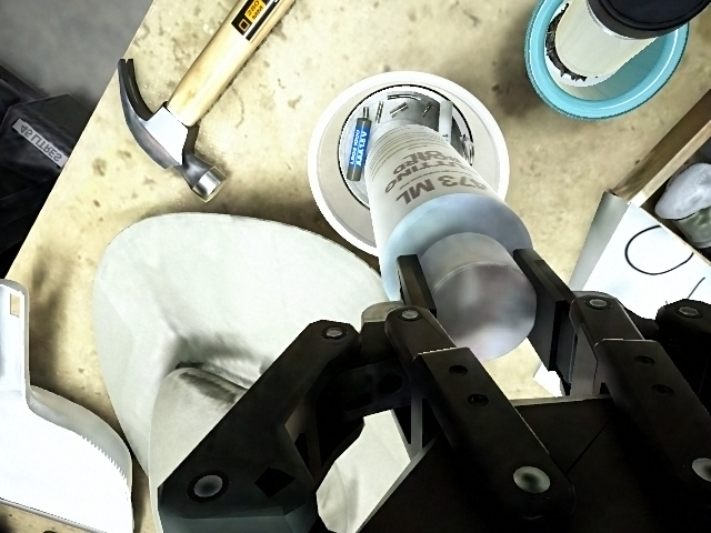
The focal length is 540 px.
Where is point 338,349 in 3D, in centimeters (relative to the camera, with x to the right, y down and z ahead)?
(-0.4, 1.8, 11.6)

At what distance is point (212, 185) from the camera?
386mm

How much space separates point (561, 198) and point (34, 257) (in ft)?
1.41

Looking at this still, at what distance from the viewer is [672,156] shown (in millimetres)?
329

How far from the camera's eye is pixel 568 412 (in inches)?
3.87

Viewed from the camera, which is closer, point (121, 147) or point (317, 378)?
point (317, 378)

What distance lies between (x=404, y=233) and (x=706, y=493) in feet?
0.37

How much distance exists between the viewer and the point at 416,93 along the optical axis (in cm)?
36.3

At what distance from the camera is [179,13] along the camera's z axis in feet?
1.20

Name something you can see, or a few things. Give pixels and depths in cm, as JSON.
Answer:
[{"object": "small battery", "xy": [359, 153], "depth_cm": 37.3}, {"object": "white bottle", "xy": [422, 204], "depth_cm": 17.2}, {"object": "hammer", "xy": [172, 124], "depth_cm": 37.3}]

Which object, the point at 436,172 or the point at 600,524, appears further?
the point at 436,172

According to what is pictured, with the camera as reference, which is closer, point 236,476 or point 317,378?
point 236,476

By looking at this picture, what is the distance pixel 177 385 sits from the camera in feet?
1.36

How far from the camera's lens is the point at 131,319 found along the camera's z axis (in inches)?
17.48

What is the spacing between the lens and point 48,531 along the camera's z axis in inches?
23.47

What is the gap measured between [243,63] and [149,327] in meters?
0.22

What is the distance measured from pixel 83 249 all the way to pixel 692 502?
46.6 cm

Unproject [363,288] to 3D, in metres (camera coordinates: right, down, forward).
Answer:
(0.005, 0.014, 0.348)
